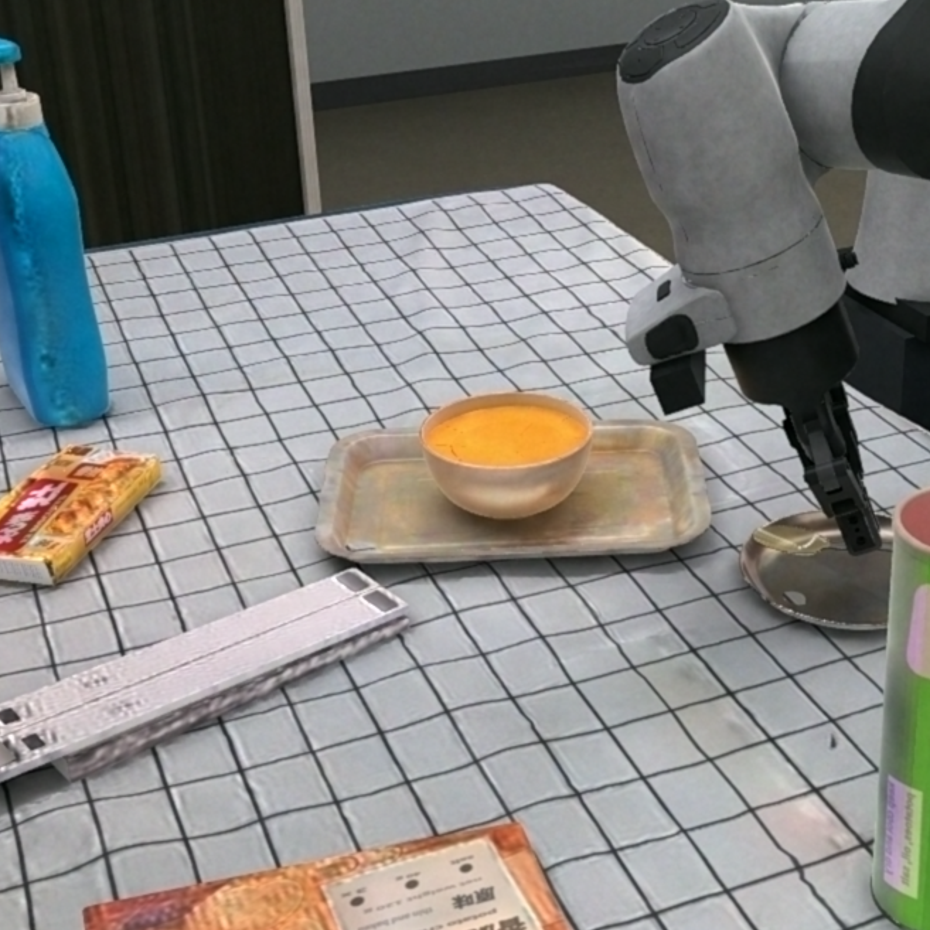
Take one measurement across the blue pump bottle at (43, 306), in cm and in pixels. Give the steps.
Real span ≈ 22.3 cm
Edge pixels: (11, 130), (65, 425)
Span in pixels = √((65 − 11)² + (425 − 130)²) = 300 px
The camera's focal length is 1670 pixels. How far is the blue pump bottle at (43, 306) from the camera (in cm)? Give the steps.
Distance from the camera = focal length × real span / span in pixels = 1670 × 22.3 / 300 = 124.1 cm
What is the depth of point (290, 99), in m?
2.191
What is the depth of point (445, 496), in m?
1.154
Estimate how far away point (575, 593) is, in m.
1.039
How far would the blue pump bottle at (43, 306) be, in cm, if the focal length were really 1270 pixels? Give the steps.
Distance from the camera = focal length × real span / span in pixels = 1270 × 22.3 / 300 = 94.4 cm
